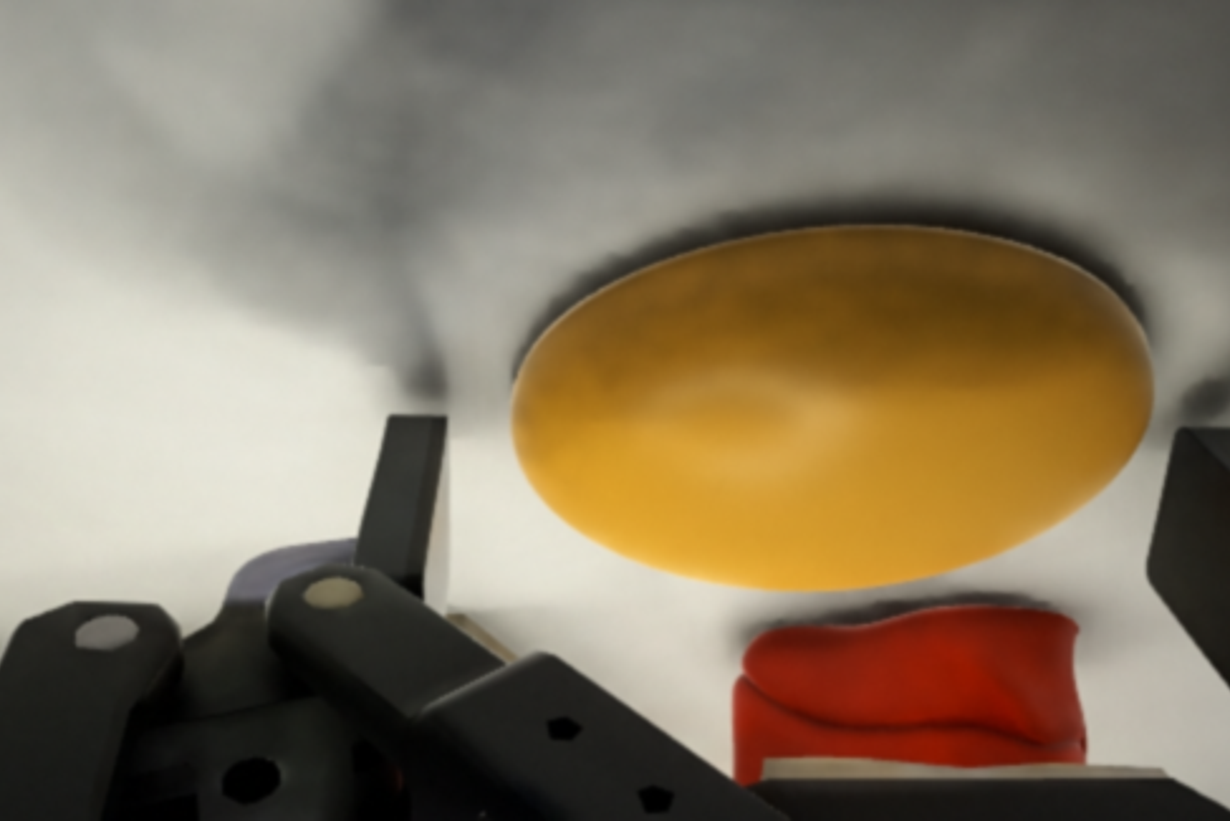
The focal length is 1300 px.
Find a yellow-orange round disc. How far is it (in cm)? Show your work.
Position in the image: (776, 468)
Edge pixels: (510, 407), (1153, 407)
Apparent span = 1153 − 510 = 643 px
True span ≈ 6.7 cm
Distance from the camera = focal length × true span / apparent span = 1300 × 6.7 / 643 = 13.5 cm
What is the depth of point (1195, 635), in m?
0.15
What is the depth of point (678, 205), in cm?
12.5
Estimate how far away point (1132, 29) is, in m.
0.10
